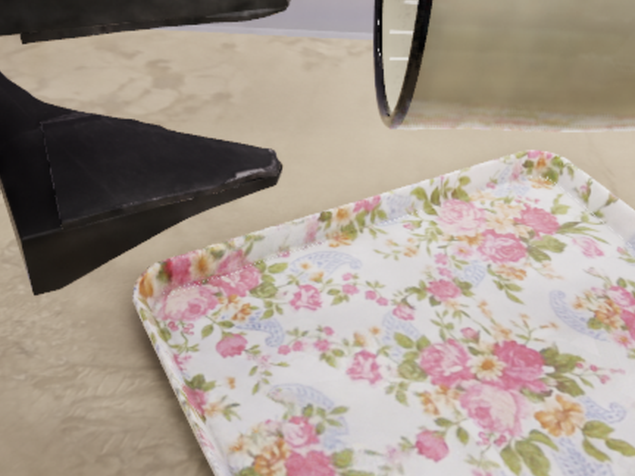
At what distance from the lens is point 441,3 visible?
140mm

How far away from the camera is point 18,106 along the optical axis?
234mm

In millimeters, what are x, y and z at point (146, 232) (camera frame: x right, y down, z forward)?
(-49, -2, 206)

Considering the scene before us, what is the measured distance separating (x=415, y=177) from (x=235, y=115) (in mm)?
140

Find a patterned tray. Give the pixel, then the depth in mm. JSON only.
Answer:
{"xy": [421, 340], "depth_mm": 372}

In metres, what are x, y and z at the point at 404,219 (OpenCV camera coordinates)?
(0.053, -0.012, 0.445)

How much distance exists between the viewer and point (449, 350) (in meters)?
0.369

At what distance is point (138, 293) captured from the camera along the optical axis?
14.40 inches

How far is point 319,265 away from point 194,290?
0.234 ft

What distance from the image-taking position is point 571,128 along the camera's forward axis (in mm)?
175

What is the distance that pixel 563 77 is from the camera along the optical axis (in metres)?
0.153

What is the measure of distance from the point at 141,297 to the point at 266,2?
0.224 meters

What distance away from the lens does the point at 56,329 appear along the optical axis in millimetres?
366

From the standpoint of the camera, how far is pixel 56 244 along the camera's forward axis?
0.194 meters

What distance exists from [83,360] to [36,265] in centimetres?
17.1
